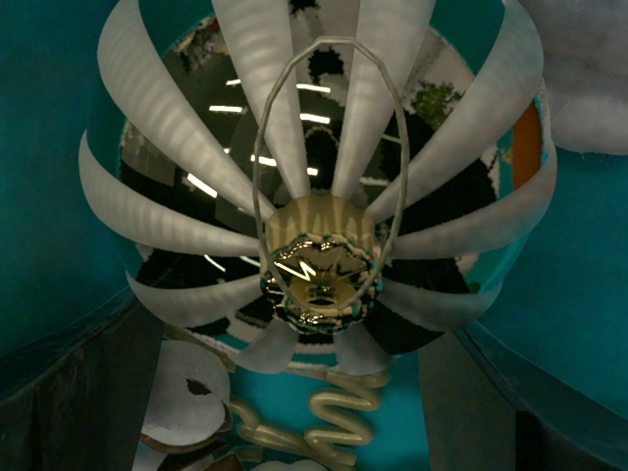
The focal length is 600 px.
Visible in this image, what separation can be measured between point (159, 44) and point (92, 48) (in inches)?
2.09

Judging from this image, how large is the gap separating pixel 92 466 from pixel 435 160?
81 millimetres

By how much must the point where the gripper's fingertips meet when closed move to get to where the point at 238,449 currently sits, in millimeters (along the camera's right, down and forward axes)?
(-17, 53, 35)

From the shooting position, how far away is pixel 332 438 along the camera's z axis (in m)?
0.172

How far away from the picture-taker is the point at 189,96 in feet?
0.211

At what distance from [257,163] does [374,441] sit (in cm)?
15.0

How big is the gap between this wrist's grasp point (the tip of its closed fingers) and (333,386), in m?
0.041

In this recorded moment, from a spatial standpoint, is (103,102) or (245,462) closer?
(103,102)

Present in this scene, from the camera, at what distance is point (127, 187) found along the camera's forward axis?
0.071 metres

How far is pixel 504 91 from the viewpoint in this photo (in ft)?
0.222

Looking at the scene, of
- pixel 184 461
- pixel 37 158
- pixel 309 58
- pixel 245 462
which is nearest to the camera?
pixel 309 58

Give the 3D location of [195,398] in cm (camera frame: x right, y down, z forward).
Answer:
(-2.9, 4.0, 14.6)

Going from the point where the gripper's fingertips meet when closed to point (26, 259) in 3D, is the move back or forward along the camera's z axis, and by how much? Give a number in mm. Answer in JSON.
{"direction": "back", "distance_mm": 40}

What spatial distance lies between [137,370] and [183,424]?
26mm

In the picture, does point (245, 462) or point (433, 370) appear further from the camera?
point (245, 462)

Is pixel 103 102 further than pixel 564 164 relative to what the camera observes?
No

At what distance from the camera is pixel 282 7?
0.207ft

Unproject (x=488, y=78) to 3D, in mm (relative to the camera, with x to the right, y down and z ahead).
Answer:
(19, -17, 67)

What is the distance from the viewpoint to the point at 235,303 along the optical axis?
0.070 metres

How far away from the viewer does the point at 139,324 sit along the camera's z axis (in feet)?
0.418

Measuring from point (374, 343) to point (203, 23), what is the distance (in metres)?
0.043

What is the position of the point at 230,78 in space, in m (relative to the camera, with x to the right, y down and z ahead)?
(-0.009, -0.017, 0.063)

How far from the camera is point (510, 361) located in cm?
10.2

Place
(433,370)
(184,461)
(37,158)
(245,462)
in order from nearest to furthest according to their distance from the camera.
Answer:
1. (37,158)
2. (433,370)
3. (184,461)
4. (245,462)

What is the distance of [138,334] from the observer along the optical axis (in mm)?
128

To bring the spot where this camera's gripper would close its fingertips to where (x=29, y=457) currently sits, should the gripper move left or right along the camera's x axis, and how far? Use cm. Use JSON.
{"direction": "left", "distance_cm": 3.6}
